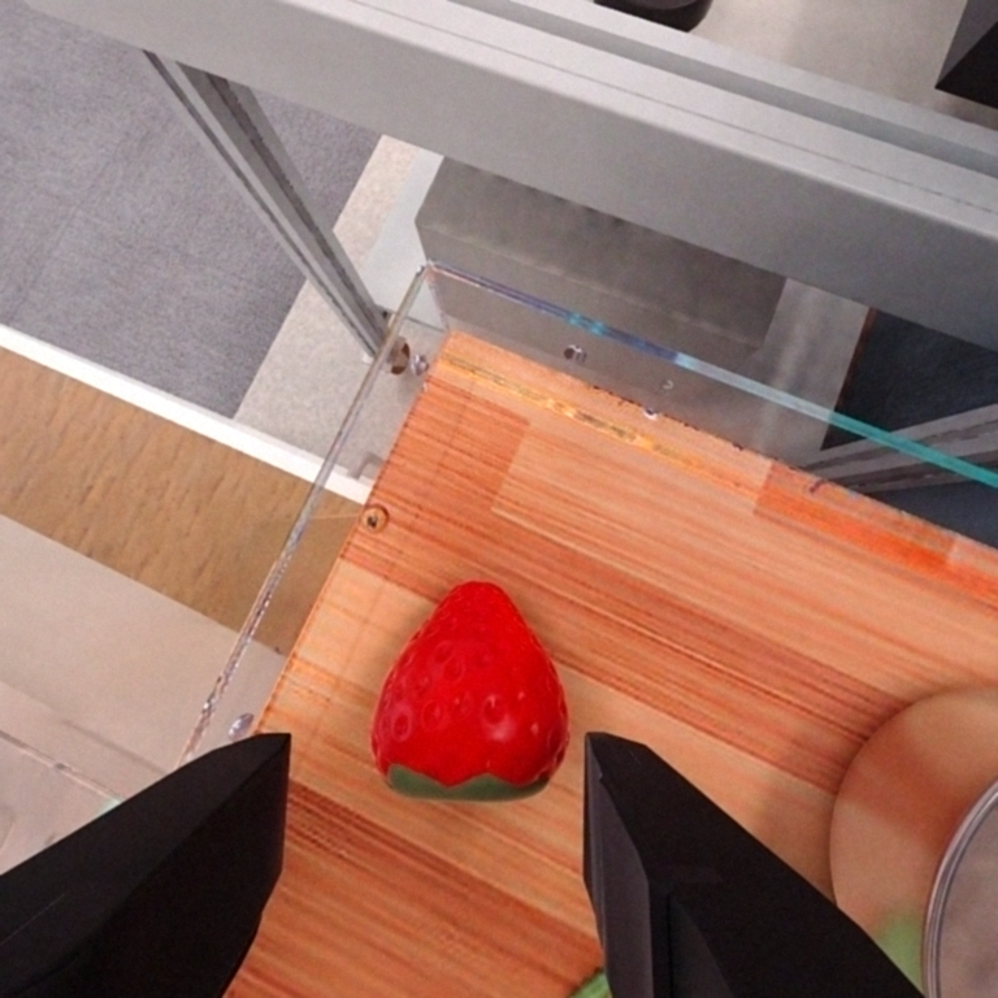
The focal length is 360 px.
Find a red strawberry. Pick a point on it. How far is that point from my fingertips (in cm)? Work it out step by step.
Where the fingertips would meet: at (438, 802), depth ~ 6.2 cm
Red strawberry: at (486, 733), depth ~ 6.3 cm
Forward = object depth - fingertip depth = 6.3 - 6.2 = 0.1 cm
Right of the fingertips ~ 0.8 cm
Down from the fingertips ~ -1.2 cm
Straight-line distance = sqrt(forward**2 + right**2 + down**2) = sqrt(0.1**2 + 0.8**2 + (-1.2)**2) = 1.4 cm
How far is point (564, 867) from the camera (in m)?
0.096
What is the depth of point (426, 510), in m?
0.106
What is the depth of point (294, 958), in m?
0.095
